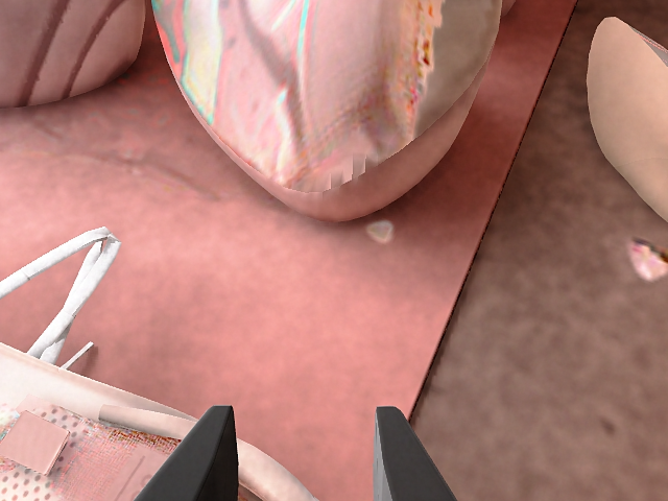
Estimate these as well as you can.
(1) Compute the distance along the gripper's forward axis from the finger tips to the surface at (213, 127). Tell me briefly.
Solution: Approximately 11.9 in.
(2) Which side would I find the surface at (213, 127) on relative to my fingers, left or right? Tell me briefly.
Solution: My answer: left.
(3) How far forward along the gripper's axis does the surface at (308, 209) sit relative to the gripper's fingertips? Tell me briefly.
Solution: 10.7 in along the approach axis.
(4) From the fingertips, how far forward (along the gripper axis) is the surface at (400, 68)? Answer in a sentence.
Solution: The surface at (400, 68) is 9.3 in ahead.
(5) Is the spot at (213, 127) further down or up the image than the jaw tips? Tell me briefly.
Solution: In the image, the spot at (213, 127) appears further up.
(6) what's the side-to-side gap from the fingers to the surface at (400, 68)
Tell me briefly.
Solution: 1.2 in right, more or less.
